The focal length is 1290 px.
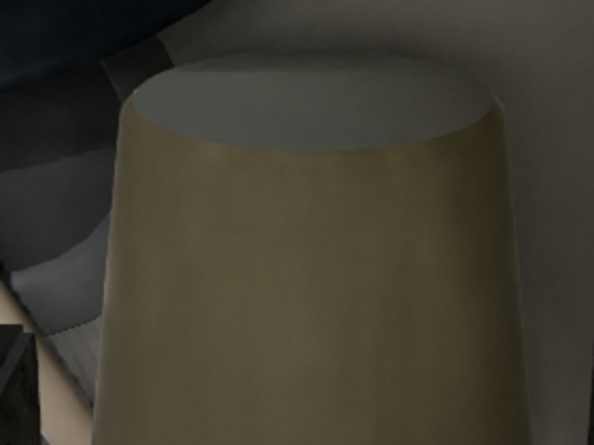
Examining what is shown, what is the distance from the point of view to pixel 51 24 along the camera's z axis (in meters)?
0.22

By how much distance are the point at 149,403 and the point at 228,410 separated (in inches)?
0.57

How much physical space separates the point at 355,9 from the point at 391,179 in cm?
6.0

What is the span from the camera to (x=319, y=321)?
18.0cm

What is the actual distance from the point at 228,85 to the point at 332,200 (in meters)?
0.04

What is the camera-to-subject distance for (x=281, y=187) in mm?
176

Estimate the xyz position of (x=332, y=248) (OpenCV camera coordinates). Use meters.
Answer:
(0.005, 0.004, 0.177)

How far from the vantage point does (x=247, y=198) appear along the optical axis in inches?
6.97

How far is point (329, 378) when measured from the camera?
18.2 cm

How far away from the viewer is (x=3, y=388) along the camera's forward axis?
182 millimetres

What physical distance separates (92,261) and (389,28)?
0.245 ft

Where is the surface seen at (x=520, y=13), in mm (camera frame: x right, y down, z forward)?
(40, -37, 227)

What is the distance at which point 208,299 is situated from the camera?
0.600 feet

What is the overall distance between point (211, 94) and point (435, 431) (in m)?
0.06

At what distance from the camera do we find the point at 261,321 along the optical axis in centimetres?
18.1

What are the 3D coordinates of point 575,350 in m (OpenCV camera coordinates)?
(0.056, 0.026, 0.261)

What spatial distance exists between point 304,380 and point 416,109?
0.145 ft

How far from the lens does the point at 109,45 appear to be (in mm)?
216
